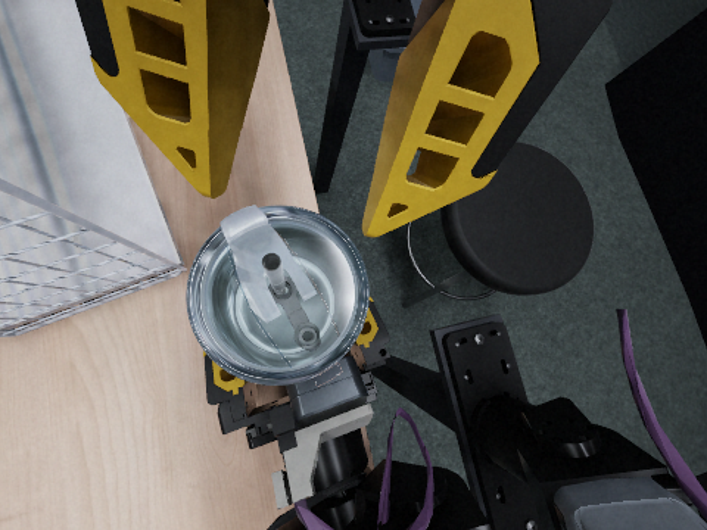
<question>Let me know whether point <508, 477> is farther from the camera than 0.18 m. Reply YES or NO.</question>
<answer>YES</answer>
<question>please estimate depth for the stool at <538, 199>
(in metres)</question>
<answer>0.670</answer>
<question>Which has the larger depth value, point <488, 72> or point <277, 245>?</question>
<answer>point <277, 245></answer>
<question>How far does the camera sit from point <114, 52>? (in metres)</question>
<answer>0.062</answer>
